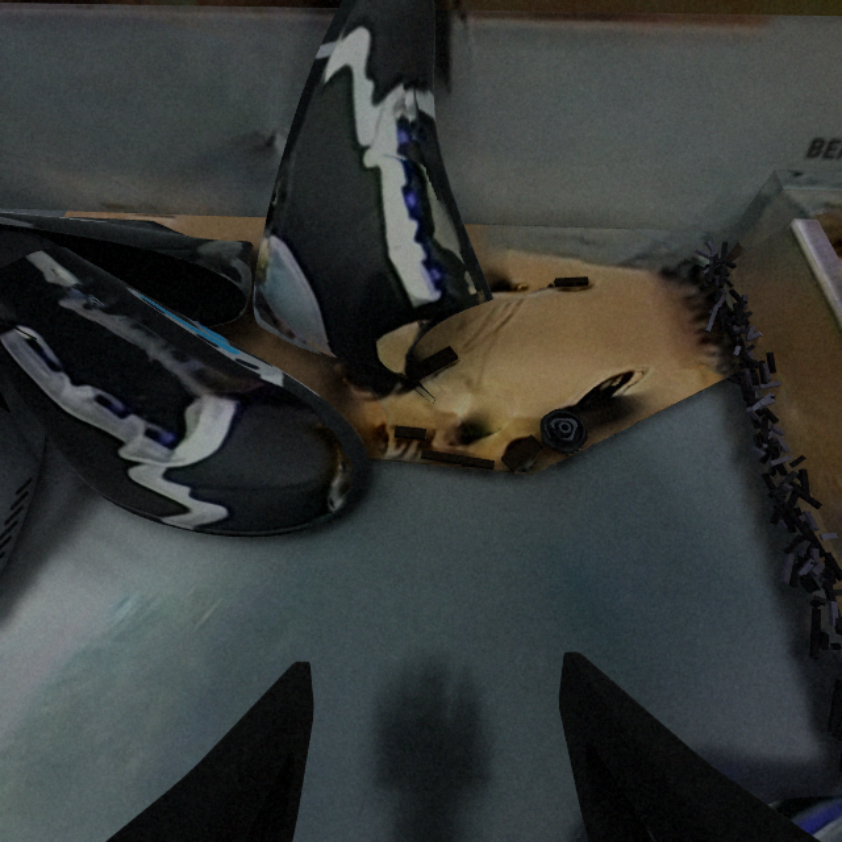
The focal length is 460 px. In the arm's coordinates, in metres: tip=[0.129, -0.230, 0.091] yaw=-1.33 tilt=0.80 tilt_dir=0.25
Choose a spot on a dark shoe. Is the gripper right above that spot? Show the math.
Dark shoe: at (195, 432)
Where the gripper would land: (429, 671)
Offset right in the image ≈ -0.126 m
Offset up in the image ≈ 0.114 m
Image right, in the arm's axes = (cos(yaw), sin(yaw)) = (cos(-1.33), sin(-1.33)) = (0.238, -0.971)
Image up, in the arm's axes = (-sin(yaw), cos(yaw)) = (0.971, 0.238)
Move = offset right × image right + offset up × image up = -0.126 × (0.238, -0.971) + 0.114 × (0.971, 0.238) = (0.081, 0.149) m
New position = tip + move = (0.129, -0.230) + (0.081, 0.149) = (0.210, -0.081) m
Distance to move = √(0.081² + 0.149²) = 0.170 m
Lined up (within 0.02 m)? 0.170 ≥ 0.02, so no
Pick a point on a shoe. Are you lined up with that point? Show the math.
Shoe: at (378, 241)
Where the gripper would land: (429, 671)
Offset right in the image ≈ -0.029 m
Offset up in the image ≈ 0.226 m
Image right, in the arm's axes = (cos(yaw), sin(yaw)) = (cos(-1.33), sin(-1.33)) = (0.238, -0.971)
Image up, in the arm's axes = (-sin(yaw), cos(yaw)) = (0.971, 0.238)
Move = offset right × image right + offset up × image up = -0.029 × (0.238, -0.971) + 0.226 × (0.971, 0.238) = (0.213, 0.082) m
New position = tip + move = (0.129, -0.230) + (0.213, 0.082) = (0.342, -0.148) m
Distance to move = √(0.213² + 0.082²) = 0.228 m
Lined up (within 0.02 m)? 0.228 ≥ 0.02, so no
